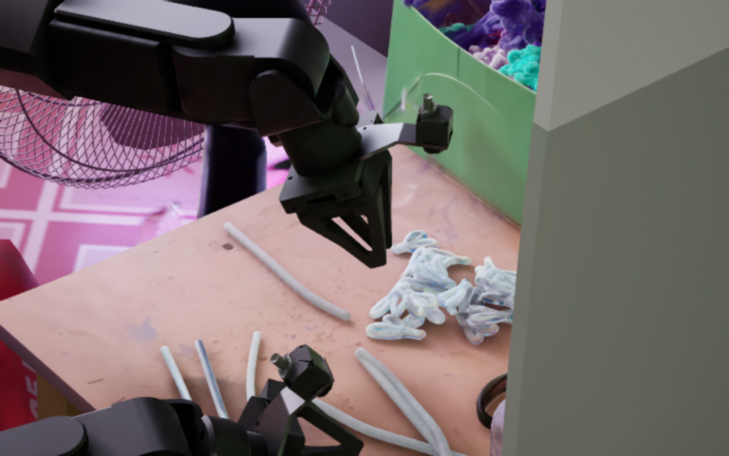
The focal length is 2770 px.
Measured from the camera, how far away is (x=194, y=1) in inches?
98.30

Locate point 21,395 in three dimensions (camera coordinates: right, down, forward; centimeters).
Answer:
(-32.0, 15.6, 258.2)

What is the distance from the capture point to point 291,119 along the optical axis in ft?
6.83

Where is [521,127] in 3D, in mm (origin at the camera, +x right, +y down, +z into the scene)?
(129, -82, 2269)

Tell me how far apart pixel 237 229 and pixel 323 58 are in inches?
9.46

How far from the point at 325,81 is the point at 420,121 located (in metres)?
0.09

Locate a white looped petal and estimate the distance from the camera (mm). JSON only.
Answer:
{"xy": [392, 330], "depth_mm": 2190}

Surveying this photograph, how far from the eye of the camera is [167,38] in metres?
2.09

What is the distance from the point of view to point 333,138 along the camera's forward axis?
6.906 feet

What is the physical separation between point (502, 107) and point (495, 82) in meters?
0.02

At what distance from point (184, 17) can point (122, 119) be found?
0.59m

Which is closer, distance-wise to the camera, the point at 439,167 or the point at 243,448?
the point at 243,448

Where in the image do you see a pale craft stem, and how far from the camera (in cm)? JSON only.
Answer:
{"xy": [217, 403], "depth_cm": 210.4}

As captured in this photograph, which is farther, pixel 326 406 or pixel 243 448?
pixel 326 406

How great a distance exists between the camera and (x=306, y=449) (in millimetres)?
1983

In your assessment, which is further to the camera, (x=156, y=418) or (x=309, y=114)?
(x=309, y=114)

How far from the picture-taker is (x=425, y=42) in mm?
2338

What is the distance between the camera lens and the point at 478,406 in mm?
2110

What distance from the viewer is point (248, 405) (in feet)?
6.34
